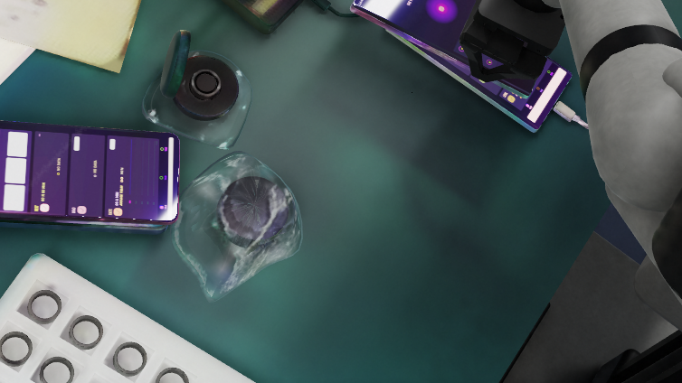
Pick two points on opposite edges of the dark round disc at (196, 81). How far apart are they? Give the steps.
True size ≈ 6.9 cm
Endpoints: (166, 55), (229, 110)
Size in the image = √((229 − 166)² + (110 − 55)²) = 84 px
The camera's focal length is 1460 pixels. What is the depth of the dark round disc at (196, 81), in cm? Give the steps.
Depth = focal length × true size ÷ size in the image = 1460 × 6.9 ÷ 84 = 119.9 cm
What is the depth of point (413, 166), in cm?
120.6
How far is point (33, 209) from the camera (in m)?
1.072
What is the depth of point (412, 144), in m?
1.214
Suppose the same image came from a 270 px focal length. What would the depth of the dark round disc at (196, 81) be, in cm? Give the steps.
Depth = focal length × true size ÷ size in the image = 270 × 6.9 ÷ 84 = 22.2 cm
